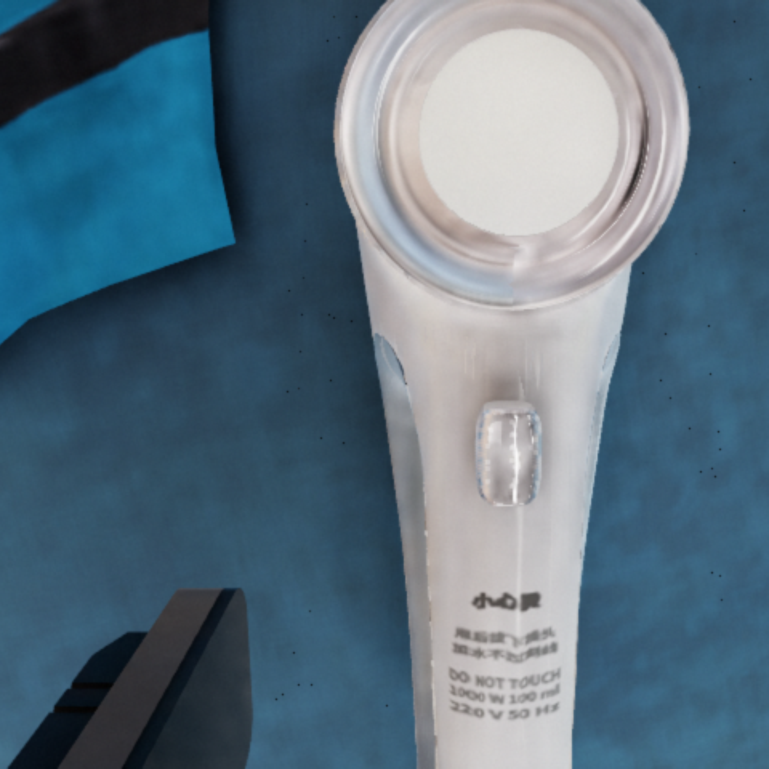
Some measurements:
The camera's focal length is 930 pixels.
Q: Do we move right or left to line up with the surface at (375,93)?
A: left
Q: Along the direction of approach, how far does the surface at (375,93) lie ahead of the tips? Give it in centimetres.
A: 5.2 cm
